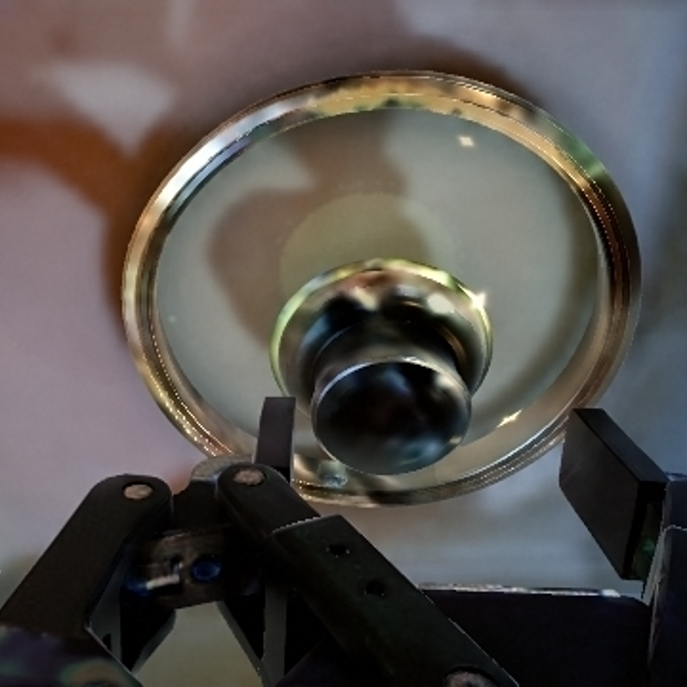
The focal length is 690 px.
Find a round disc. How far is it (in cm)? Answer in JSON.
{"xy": [514, 294], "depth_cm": 19.2}
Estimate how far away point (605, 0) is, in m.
0.170
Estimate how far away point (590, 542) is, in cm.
29.9
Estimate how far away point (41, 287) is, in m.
0.221
